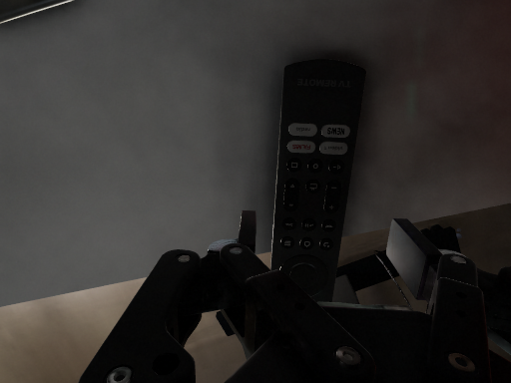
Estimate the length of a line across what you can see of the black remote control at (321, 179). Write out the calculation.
Real size ≈ 3.9 cm
Opposite edges: (276, 173), (350, 184)
Size in pixels = sqrt((350 - 276)^2 + (184 - 173)^2) = 75 px
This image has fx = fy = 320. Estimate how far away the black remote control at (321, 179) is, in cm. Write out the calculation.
Depth = focal length * real size / size in pixels = 320 * 3.9 / 75 = 16.6 cm
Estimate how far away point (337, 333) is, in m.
0.077
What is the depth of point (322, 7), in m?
0.156
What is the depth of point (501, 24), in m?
0.157
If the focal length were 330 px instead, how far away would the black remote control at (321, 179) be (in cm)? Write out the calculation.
Depth = focal length * real size / size in pixels = 330 * 3.9 / 75 = 17.2 cm
